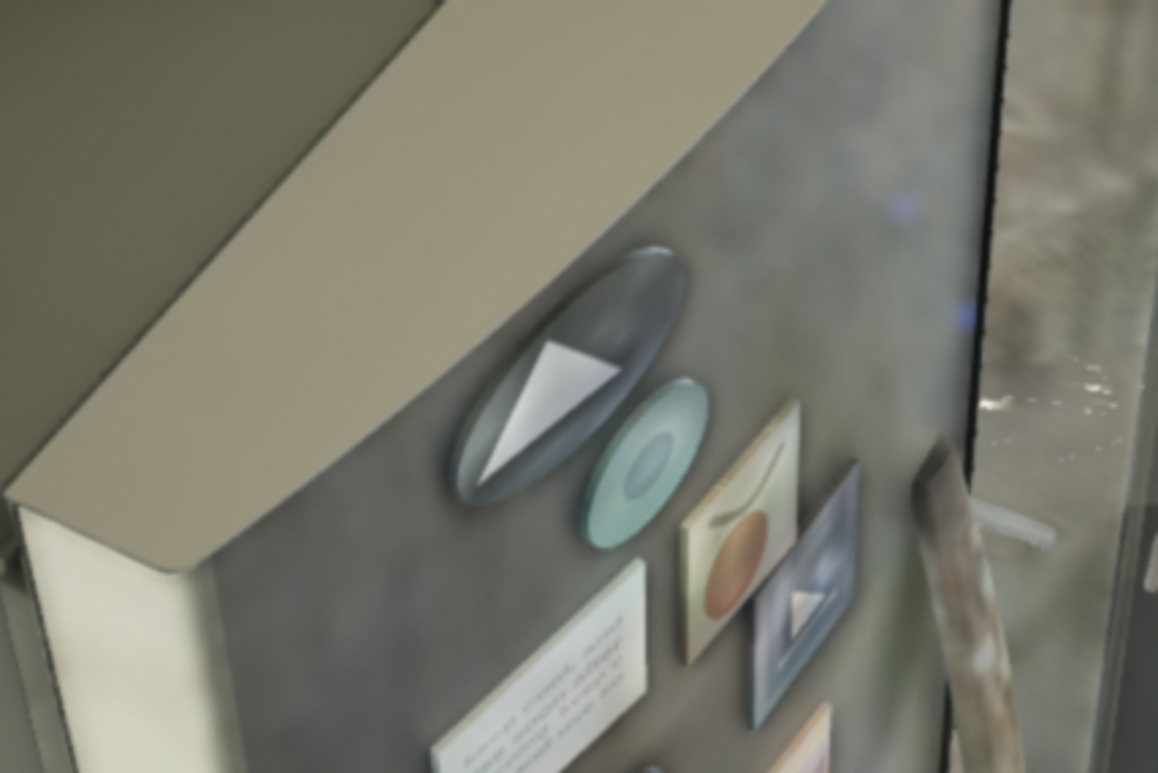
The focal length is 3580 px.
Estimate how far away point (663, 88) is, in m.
1.007
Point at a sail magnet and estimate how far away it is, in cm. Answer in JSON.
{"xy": [779, 652], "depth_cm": 122.3}
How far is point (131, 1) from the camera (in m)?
1.117
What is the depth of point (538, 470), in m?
1.005
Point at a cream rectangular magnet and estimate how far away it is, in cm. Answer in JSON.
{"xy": [760, 478], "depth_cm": 113.6}
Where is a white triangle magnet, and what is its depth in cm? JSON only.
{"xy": [573, 372], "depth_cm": 99.2}
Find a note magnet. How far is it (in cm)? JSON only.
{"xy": [587, 676], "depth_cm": 109.8}
